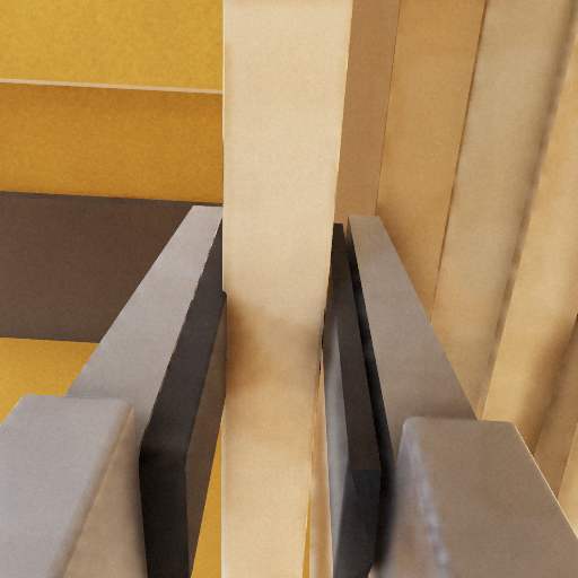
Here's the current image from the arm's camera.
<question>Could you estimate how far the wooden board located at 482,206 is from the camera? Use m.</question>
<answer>0.084 meters.</answer>
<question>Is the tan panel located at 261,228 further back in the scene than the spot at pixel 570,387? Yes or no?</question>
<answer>No.</answer>
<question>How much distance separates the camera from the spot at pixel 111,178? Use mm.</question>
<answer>529 millimeters.</answer>
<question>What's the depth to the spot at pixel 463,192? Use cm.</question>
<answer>8.3 centimeters.</answer>
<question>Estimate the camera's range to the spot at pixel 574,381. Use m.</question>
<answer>0.089 meters.</answer>
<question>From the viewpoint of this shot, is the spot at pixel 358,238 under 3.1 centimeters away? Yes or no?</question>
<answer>No.</answer>
